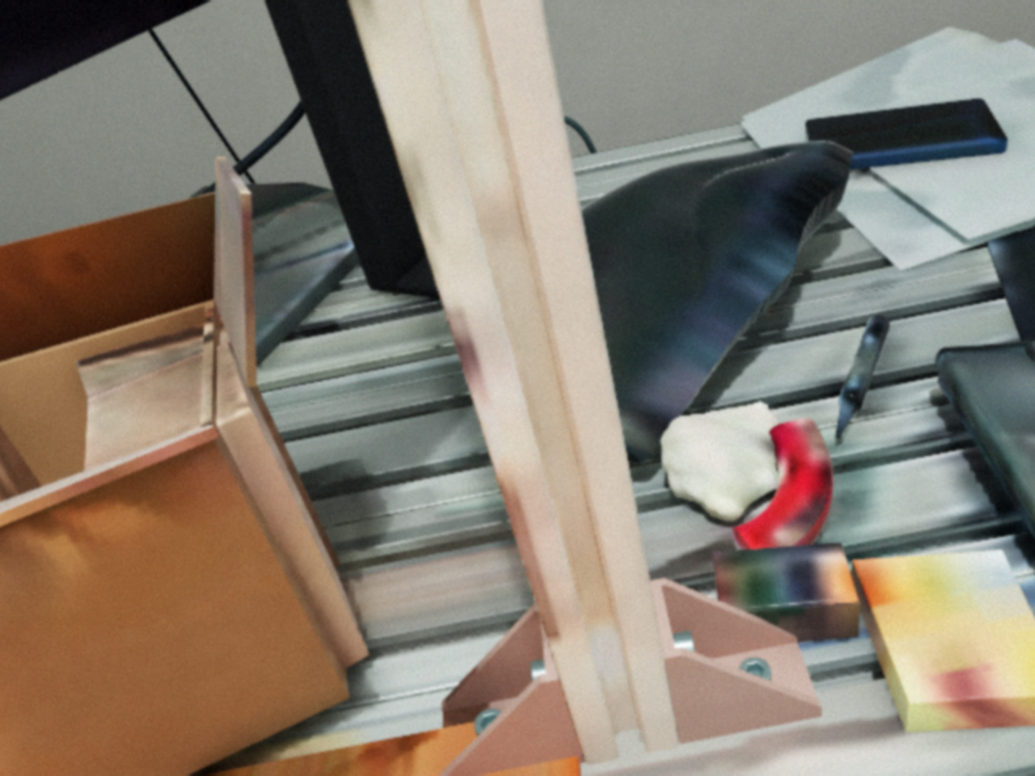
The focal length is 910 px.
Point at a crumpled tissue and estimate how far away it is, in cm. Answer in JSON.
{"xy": [712, 472], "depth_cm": 34.3}
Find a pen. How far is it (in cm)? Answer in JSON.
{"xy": [859, 371], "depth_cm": 38.6}
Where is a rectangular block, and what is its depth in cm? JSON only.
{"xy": [979, 636], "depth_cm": 27.1}
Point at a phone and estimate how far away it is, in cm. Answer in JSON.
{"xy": [946, 123], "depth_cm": 54.3}
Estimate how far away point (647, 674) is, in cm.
25.3
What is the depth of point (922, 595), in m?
0.286
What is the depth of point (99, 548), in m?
0.242
